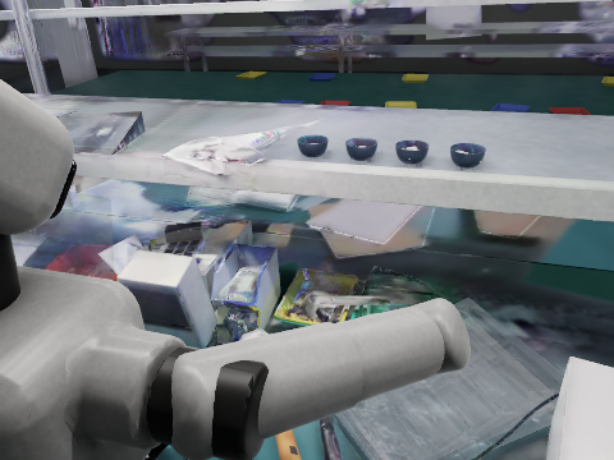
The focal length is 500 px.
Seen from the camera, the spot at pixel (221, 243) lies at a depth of 131.1cm.
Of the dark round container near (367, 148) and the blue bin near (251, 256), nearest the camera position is the dark round container.
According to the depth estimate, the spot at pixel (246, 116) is 128.8cm from the camera.
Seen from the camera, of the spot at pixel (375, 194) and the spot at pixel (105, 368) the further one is the spot at pixel (375, 194).
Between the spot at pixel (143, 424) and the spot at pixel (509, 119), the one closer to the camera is the spot at pixel (143, 424).
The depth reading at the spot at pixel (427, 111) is 126.3cm.
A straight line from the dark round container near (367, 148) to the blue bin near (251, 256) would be 50.5cm long.
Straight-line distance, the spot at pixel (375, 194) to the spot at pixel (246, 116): 51.1cm.
